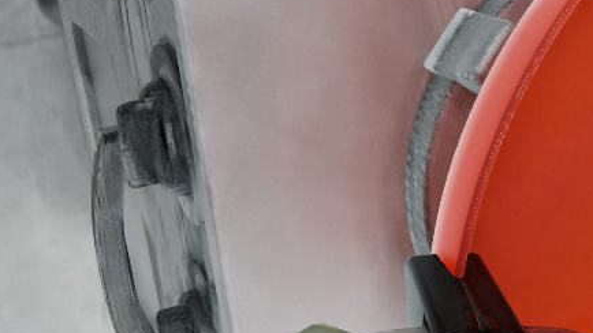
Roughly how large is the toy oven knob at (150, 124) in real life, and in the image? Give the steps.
Real size ≈ 3.3 cm
Endpoints: (144, 85), (159, 182)
Size in the image = √((159 − 144)² + (182 − 85)²) = 98 px
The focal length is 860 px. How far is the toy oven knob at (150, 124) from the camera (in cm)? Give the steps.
Distance = focal length × real size ÷ size in the image = 860 × 3.3 ÷ 98 = 29.0 cm
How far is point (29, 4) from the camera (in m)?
0.621
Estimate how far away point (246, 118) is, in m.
0.226
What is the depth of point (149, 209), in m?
0.390
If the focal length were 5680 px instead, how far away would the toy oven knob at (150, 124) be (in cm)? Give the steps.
Distance = focal length × real size ÷ size in the image = 5680 × 3.3 ÷ 98 = 191.3 cm
